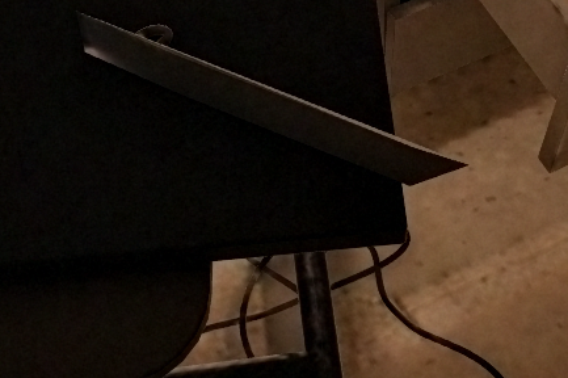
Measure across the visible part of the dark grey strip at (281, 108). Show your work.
Real size ≈ 21.8 cm
Edges: (77, 17), (435, 177)
Apparent size = √((435 - 77)² + (177 - 17)²) = 392 px
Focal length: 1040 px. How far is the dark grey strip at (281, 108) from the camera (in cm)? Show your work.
Depth = focal length · real size / apparent size = 1040 · 21.8 / 392 = 57.8 cm
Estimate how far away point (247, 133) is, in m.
0.57
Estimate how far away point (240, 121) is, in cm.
57.5
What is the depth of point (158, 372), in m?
0.52
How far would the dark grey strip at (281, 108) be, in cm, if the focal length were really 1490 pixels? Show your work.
Depth = focal length · real size / apparent size = 1490 · 21.8 / 392 = 82.9 cm
